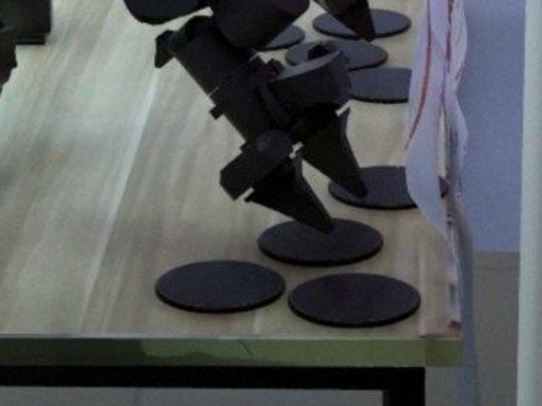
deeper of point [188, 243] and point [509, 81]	Point [509, 81]
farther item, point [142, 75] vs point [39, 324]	Point [142, 75]
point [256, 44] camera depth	2.17 m
